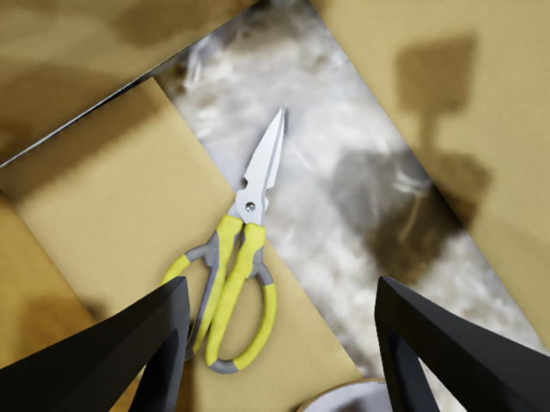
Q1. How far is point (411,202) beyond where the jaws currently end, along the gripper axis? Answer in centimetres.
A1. 22.4 centimetres

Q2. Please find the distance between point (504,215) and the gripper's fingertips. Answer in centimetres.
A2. 24.4 centimetres

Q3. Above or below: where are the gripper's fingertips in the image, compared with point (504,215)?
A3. below

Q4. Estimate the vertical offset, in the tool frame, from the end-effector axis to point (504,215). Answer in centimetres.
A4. 6.3 centimetres down

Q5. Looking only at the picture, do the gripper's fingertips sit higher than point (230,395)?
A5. yes

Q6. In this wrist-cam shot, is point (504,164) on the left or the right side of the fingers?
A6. right

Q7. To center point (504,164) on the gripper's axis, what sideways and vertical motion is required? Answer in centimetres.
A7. 14.5 centimetres right and 1.9 centimetres down

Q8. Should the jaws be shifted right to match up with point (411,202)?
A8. yes

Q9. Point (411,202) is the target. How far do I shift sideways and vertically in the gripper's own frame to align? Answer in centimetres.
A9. 11.4 centimetres right and 7.8 centimetres down

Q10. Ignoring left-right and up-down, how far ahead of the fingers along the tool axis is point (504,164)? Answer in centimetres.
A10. 15.8 centimetres

